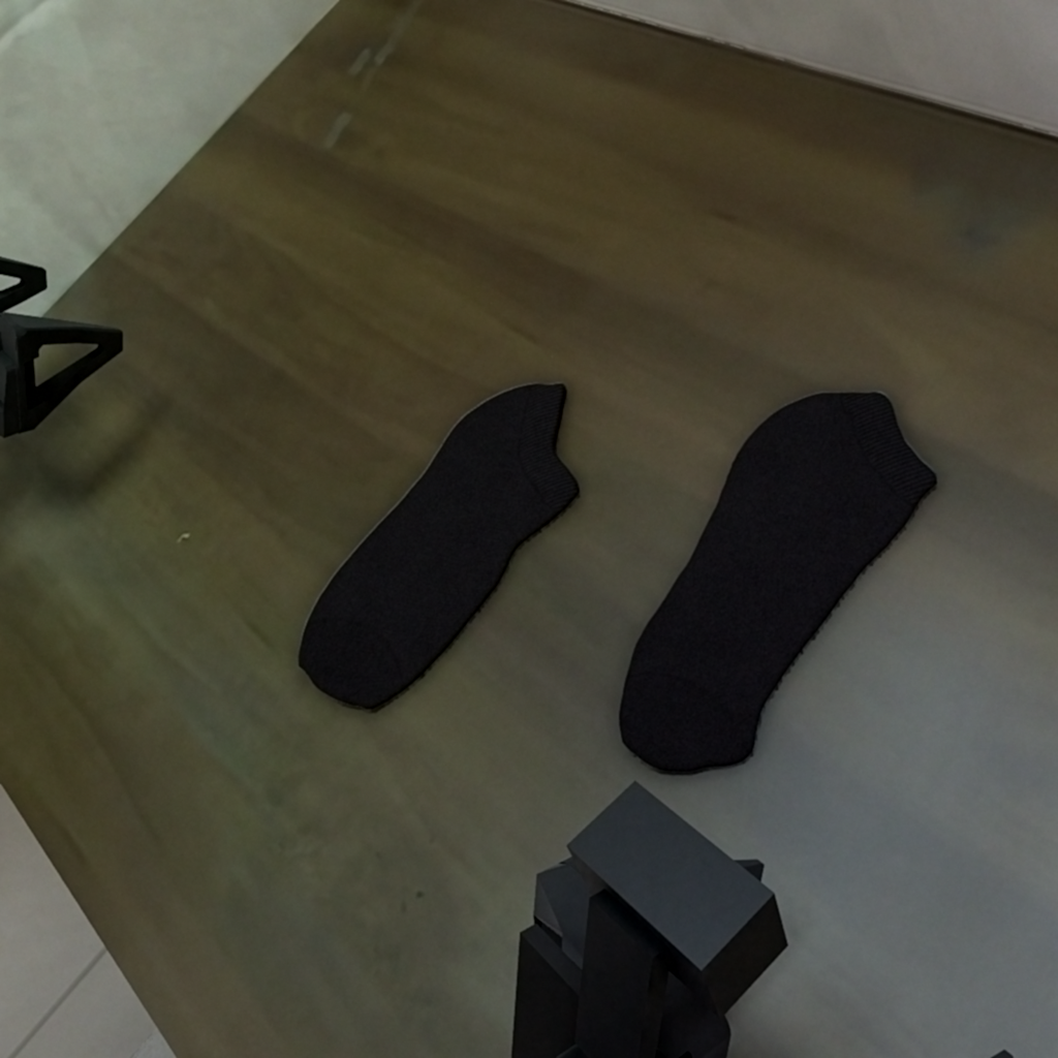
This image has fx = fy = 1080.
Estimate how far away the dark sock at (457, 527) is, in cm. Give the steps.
Actual span ≈ 19.3 cm
Opposite edges: (319, 690), (565, 403)
Span in pixels = sqrt((565 - 319)^2 + (690 - 403)^2) = 378 px
Distance = focal length * actual span / span in pixels = 1080 * 19.3 / 378 = 55.1 cm
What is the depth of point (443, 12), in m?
0.779
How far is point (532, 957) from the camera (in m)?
0.298
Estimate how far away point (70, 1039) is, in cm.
135.8
